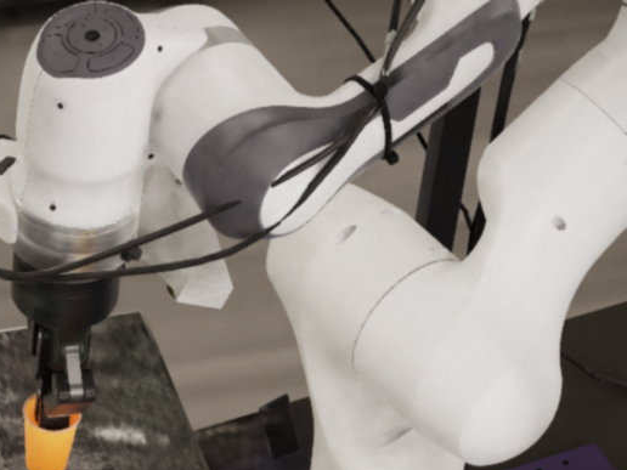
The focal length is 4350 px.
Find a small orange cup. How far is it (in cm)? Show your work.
Position in the image: (43, 447)
Opposite edges: (24, 431), (71, 445)
Size in pixels = sqrt((71 - 24)^2 + (445 - 431)^2) = 49 px
True size ≈ 3.5 cm
Distance from the camera = focal length * true size / size in pixels = 4350 * 3.5 / 49 = 310.7 cm
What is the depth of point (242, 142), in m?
2.813
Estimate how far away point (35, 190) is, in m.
2.882
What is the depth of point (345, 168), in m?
2.855
